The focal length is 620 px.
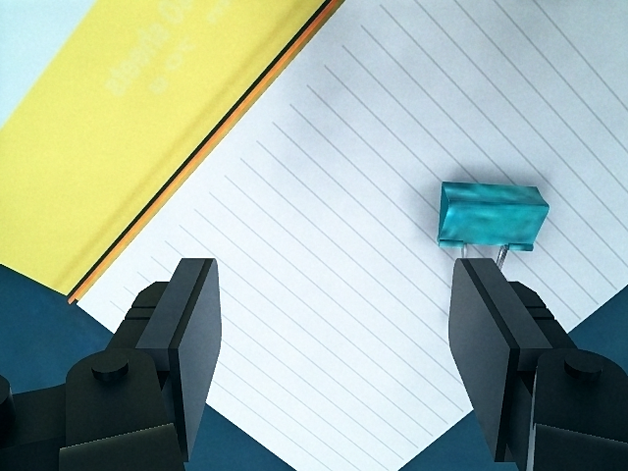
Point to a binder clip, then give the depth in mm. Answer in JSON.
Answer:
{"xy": [482, 225], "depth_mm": 201}

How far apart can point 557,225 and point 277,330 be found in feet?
0.345

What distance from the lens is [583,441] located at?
67 mm

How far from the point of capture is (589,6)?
18.5 centimetres

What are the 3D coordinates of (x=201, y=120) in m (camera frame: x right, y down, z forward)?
(-0.036, -0.037, 0.201)

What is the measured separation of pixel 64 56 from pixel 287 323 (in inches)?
4.52

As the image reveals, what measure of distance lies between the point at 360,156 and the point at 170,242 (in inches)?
2.84

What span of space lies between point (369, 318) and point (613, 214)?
9.1 centimetres

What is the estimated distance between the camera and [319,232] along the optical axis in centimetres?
21.3

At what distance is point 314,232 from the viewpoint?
0.213 meters

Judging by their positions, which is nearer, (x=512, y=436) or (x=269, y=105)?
(x=512, y=436)

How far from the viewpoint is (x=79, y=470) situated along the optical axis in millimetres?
63

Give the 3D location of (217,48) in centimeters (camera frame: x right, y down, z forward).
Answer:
(-2.9, -5.7, 18.9)

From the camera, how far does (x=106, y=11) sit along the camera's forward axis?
0.582ft

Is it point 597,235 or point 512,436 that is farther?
point 597,235

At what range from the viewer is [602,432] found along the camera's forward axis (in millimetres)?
76

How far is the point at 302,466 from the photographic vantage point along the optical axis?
252 mm

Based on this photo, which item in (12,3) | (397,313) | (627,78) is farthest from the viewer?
(397,313)
